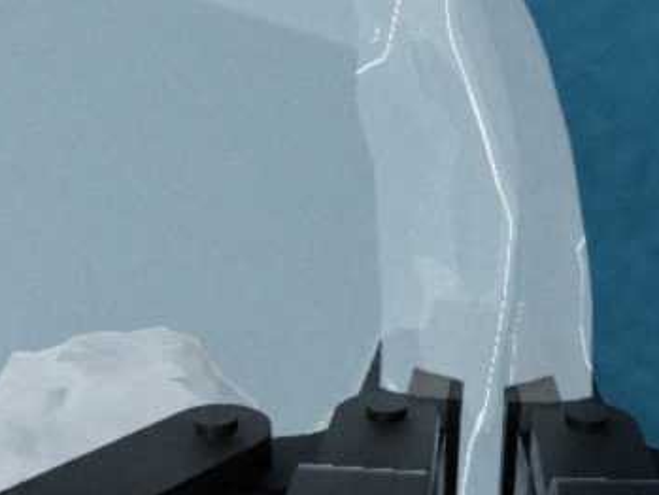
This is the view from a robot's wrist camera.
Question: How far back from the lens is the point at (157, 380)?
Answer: 26.7 cm.

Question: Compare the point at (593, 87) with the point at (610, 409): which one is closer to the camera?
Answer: The point at (610, 409).

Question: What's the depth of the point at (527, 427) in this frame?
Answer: 12.3 cm.

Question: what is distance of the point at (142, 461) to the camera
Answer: 10.8 cm.

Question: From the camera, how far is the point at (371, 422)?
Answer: 11.6 cm.

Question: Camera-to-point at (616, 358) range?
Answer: 25.5 cm.

